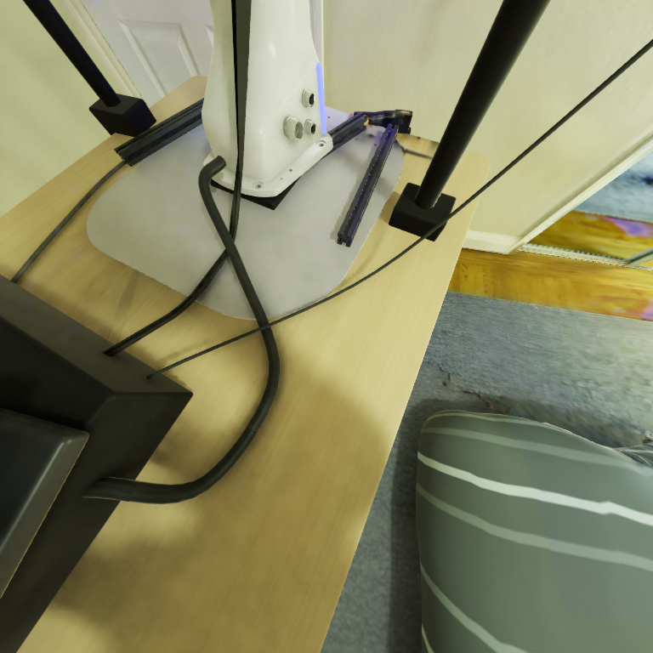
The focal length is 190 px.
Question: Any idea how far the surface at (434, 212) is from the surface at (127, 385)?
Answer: Roughly 39.0 centimeters

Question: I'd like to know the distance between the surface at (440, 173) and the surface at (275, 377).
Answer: Roughly 30.4 centimeters

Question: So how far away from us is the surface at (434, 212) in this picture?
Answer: Roughly 26.3 centimeters

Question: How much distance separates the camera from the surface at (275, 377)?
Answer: Roughly 21.2 centimeters

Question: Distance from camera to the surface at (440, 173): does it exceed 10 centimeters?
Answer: Yes

